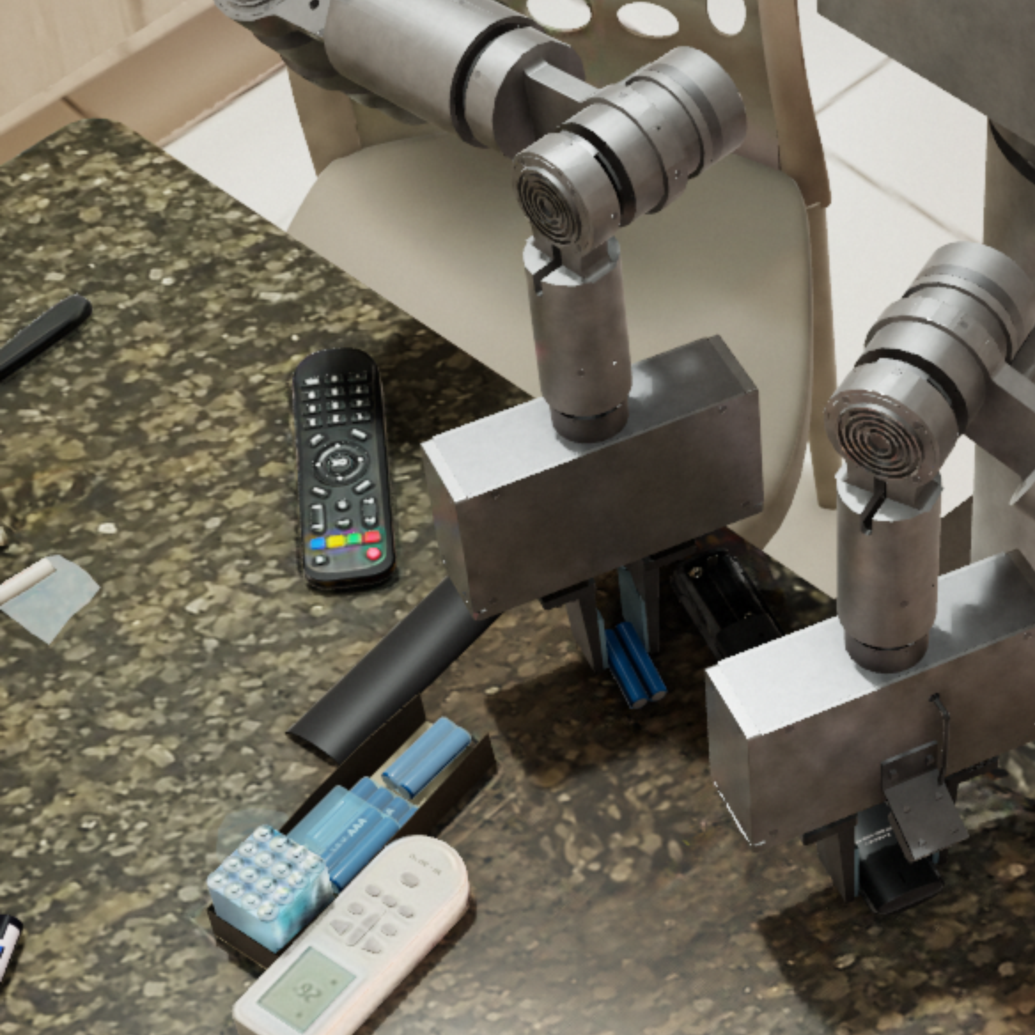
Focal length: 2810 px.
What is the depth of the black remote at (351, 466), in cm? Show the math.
Real size ~ 4.9 cm
Edge pixels: (298, 470), (389, 464)
Size in pixels = sqrt((389 - 298)**2 + (470 - 464)**2) = 91 px
Distance from the camera = focal length * real size / size in pixels = 2810 * 4.9 / 91 = 151.3 cm
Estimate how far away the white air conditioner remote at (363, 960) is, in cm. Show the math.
Real size ~ 4.8 cm
Edge pixels: (317, 916), (393, 988)
Size in pixels = sqrt((393 - 317)**2 + (988 - 916)**2) = 105 px
Distance from the camera = focal length * real size / size in pixels = 2810 * 4.8 / 105 = 128.5 cm
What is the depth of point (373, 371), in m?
1.52
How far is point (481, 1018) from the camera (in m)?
1.28
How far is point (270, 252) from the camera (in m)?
1.62
